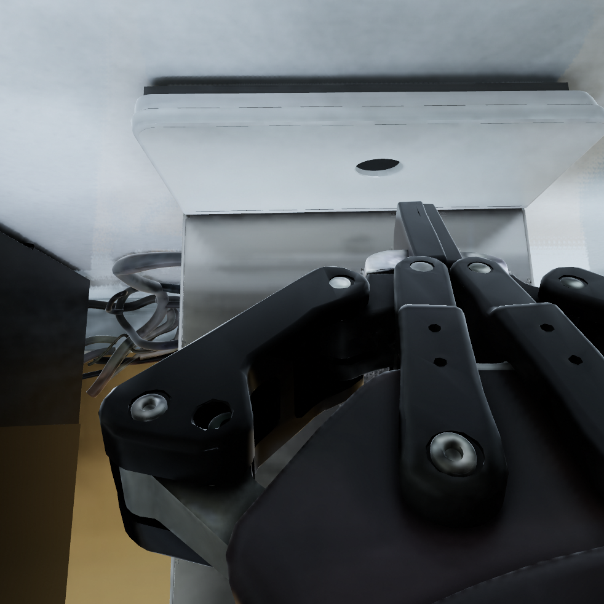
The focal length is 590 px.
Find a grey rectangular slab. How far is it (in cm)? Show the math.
Location: (187, 168)
Endpoints: (158, 169), (570, 164)
Span in pixels = √((570 − 158)² + (169 − 164)²) = 412 px
Actual span ≈ 17.3 cm
Distance from the camera = focal length × actual span ÷ span in pixels = 590 × 17.3 ÷ 412 = 24.8 cm
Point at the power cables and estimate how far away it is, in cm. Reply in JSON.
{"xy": [174, 343], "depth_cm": 49.9}
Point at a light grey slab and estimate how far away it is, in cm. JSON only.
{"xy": [421, 103], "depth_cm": 21.4}
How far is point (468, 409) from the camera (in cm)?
8.0
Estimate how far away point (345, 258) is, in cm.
29.9
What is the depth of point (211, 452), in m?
0.080
